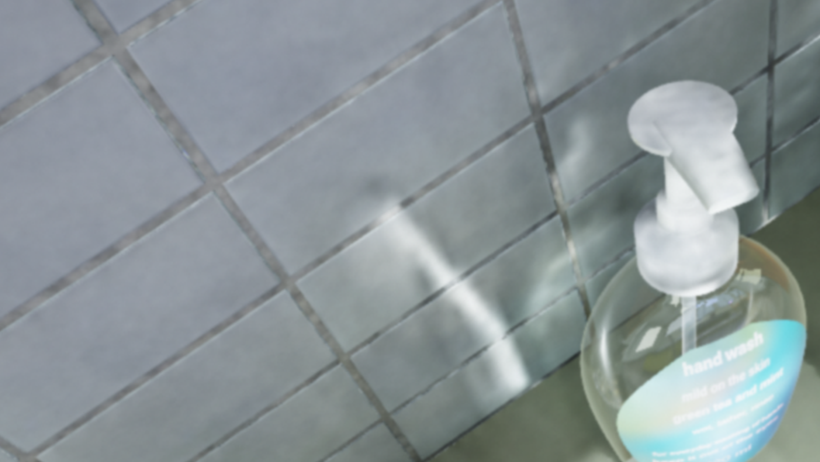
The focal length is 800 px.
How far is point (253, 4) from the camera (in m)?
0.196
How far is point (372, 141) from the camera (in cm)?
23.9
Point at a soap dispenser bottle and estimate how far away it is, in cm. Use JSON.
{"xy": [684, 376], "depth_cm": 24.9}
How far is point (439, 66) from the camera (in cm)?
23.4
